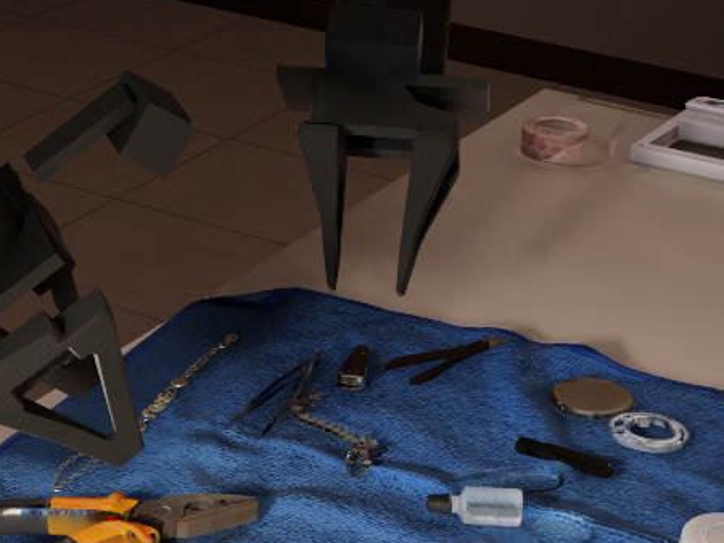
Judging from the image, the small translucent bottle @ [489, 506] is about 3 cm long.
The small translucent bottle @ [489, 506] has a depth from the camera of 100 cm.
